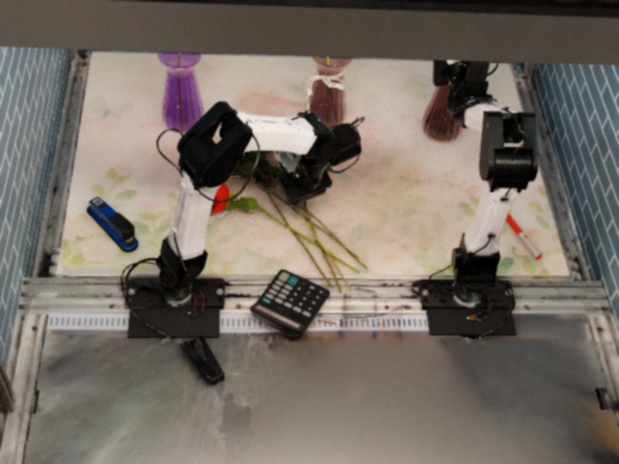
What's the distance to the blue stapler at x=111, y=227 from the camera position?
1.90 meters.
What's the z-distance of the surface at x=288, y=74 from the camera?
2.28 meters.
What depth does the camera see the red rose at x=232, y=205 at?
1.95 meters.
What distance separates the black stapler at x=210, y=372 from the red rose at x=232, y=205?
0.43 meters.
The surface at x=267, y=388 — depth?
1.70 meters.
how far away is the surface at x=594, y=167 from the camera in this shot
1.97 meters.
